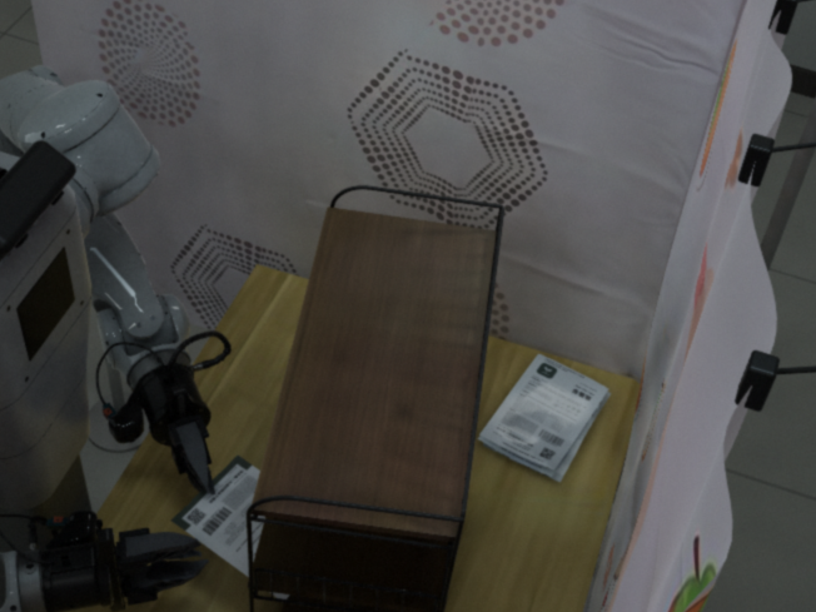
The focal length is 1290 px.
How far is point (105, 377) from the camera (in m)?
2.626
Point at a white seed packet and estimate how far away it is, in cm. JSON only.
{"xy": [541, 413], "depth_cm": 176.5}
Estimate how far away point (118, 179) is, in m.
1.391
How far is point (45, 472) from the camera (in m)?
1.439
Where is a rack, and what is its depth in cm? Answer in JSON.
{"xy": [373, 608], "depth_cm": 153.9}
